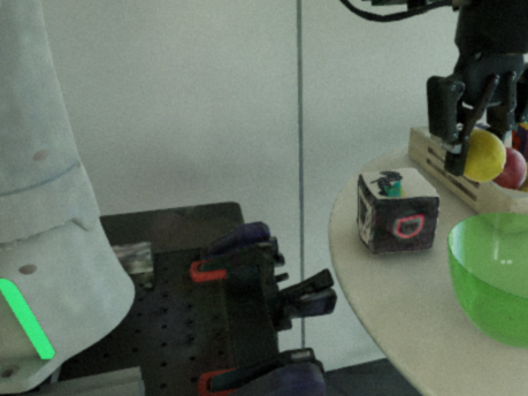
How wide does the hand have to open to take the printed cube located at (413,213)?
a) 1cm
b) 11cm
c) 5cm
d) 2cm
b
